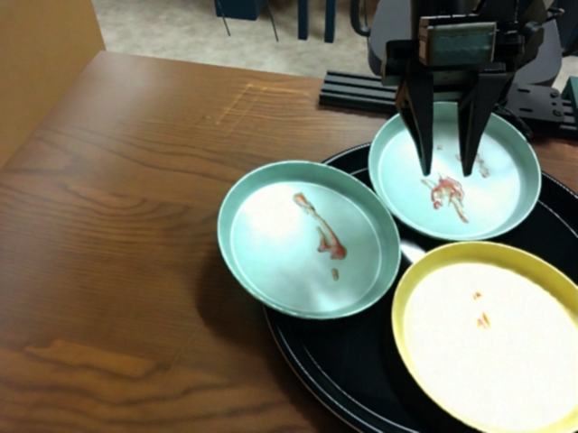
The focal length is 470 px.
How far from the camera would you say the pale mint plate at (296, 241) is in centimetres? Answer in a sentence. The depth is 47.3cm.
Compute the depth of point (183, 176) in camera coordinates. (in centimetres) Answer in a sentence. The camera is 56.5cm from point (183, 176).
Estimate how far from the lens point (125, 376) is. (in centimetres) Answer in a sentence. I'd estimate 41.4cm.
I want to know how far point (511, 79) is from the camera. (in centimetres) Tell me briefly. 55.7cm, roughly.
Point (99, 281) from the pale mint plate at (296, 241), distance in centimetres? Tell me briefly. 20.5cm
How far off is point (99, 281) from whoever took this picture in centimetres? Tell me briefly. 47.5cm.
